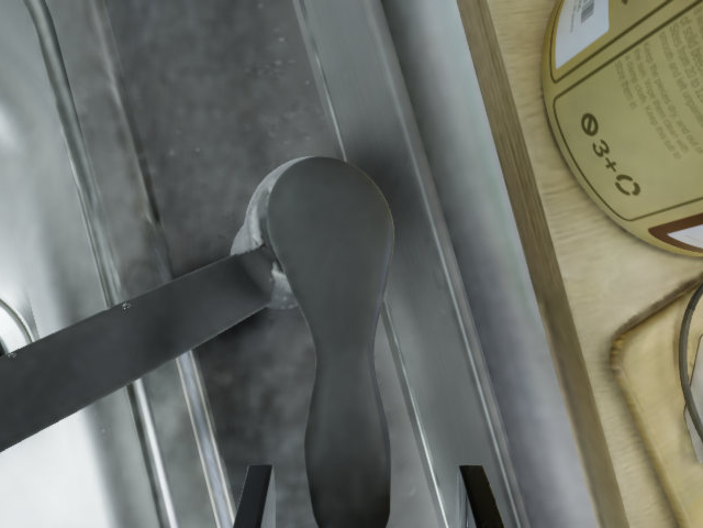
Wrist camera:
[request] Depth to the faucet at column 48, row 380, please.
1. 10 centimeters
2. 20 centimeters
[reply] 2
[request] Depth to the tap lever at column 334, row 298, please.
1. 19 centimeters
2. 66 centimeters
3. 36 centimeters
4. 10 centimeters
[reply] 1
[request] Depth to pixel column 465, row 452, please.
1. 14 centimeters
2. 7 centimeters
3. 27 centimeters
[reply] 3
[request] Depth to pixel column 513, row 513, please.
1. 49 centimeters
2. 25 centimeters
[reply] 2
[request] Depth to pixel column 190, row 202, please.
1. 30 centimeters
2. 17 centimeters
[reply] 1
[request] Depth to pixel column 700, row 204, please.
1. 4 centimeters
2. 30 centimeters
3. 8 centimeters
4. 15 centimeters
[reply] 2
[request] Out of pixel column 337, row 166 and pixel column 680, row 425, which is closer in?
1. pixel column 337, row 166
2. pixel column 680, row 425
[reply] 1
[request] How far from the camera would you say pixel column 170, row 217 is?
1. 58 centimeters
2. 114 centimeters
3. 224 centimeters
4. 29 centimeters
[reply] 4
